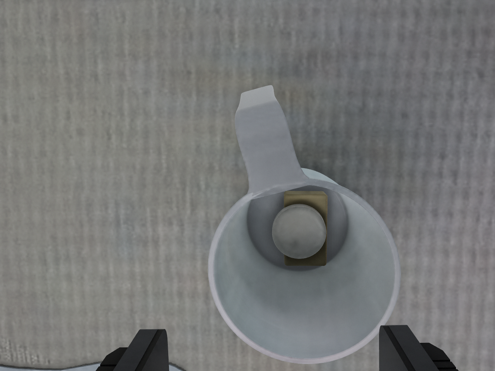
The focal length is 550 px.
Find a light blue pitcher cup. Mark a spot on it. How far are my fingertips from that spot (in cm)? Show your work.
Where the fingertips would meet: at (272, 364), depth ≈ 15.0 cm
Light blue pitcher cup: at (347, 291), depth ≈ 27.6 cm
Forward = object depth - fingertip depth = 27.6 - 15.0 = 12.6 cm
Right of the fingertips ≈ 4.3 cm
Down from the fingertips ≈ 0.4 cm
Total distance = √(forward² + right² + down²) = √(12.6² + 4.3² + 0.4²) = 13.3 cm
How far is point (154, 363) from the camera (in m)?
0.136
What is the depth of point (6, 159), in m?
0.338
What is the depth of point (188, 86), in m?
0.324
